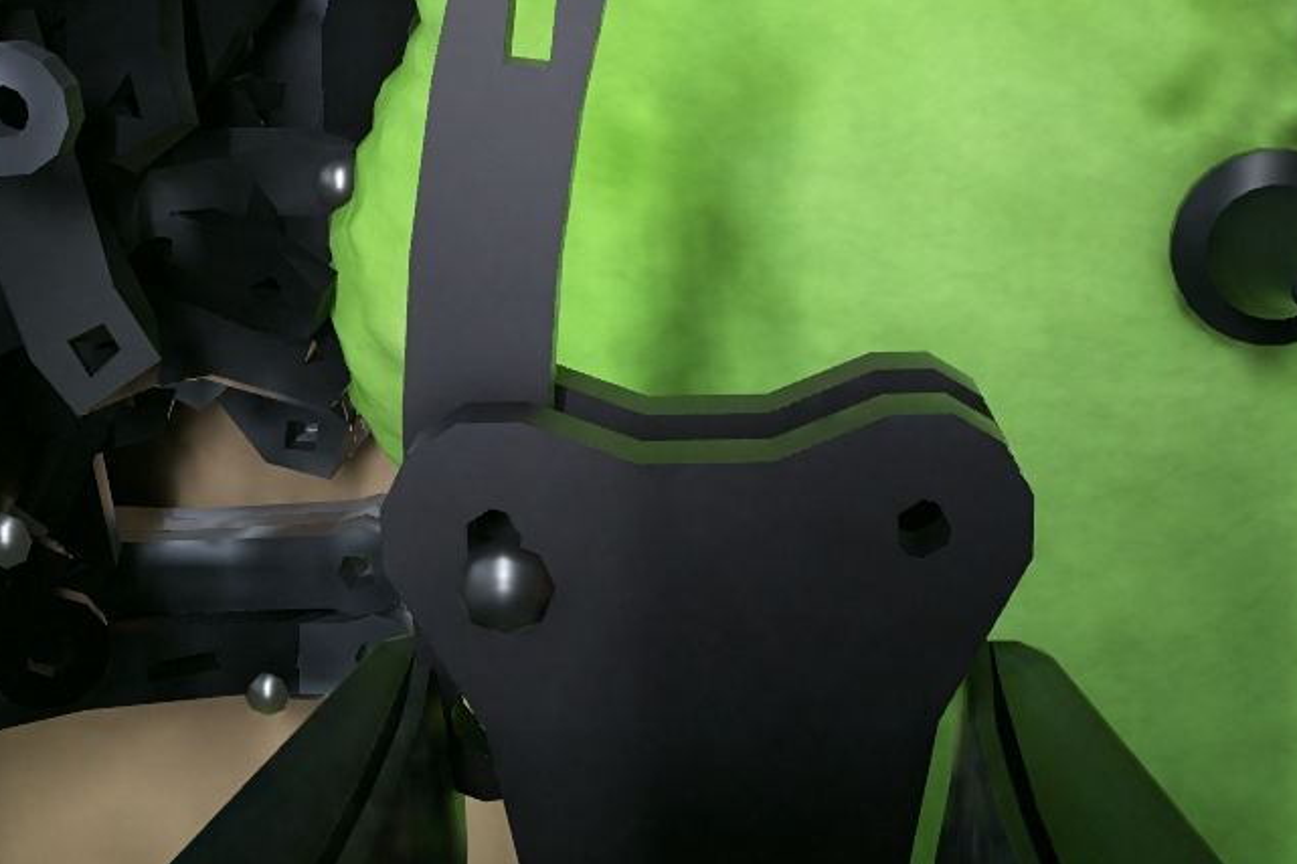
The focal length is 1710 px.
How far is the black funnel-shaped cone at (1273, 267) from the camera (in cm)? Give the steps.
Physical span ≈ 1.6 cm
Edges: (1273, 147), (1273, 345)
Span in pixels = 345 - 147 = 198 px
Distance = focal length × physical span / span in pixels = 1710 × 1.6 / 198 = 13.8 cm
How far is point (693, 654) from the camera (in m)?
0.076
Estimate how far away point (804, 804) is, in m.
0.078
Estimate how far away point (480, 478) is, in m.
0.074
